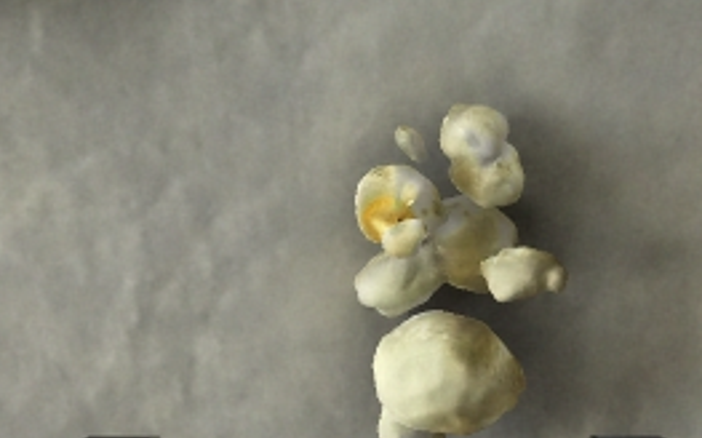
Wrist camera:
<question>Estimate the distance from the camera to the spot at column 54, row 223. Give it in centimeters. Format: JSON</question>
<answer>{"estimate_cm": 20.6}</answer>
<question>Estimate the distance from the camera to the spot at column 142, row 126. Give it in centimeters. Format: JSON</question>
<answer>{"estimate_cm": 20.0}</answer>
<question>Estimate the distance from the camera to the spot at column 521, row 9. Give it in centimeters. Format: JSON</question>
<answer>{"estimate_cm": 19.2}</answer>
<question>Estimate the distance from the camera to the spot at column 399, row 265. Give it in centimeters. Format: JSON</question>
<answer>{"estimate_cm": 19.9}</answer>
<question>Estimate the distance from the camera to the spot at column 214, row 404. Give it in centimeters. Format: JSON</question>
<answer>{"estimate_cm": 21.6}</answer>
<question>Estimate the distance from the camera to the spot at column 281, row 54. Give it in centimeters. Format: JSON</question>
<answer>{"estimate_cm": 19.5}</answer>
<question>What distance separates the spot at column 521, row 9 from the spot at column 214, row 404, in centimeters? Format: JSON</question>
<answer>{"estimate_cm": 5.9}</answer>
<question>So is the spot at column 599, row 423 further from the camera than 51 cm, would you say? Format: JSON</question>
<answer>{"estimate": false}</answer>
